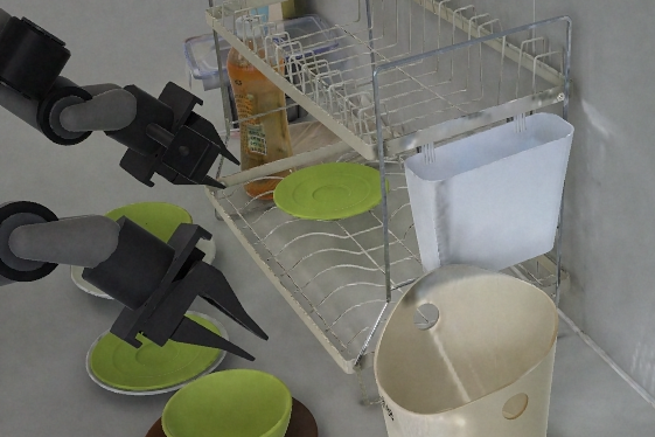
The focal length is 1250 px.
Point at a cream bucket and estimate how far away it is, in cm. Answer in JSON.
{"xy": [461, 394], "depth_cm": 111.0}
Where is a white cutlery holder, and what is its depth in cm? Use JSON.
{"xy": [492, 227], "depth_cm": 105.5}
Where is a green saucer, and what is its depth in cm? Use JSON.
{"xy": [350, 196], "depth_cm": 136.3}
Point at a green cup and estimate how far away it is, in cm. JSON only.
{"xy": [239, 431], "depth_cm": 109.9}
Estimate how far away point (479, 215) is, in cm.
104.0
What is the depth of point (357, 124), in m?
1.562
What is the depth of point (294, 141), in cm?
158.2
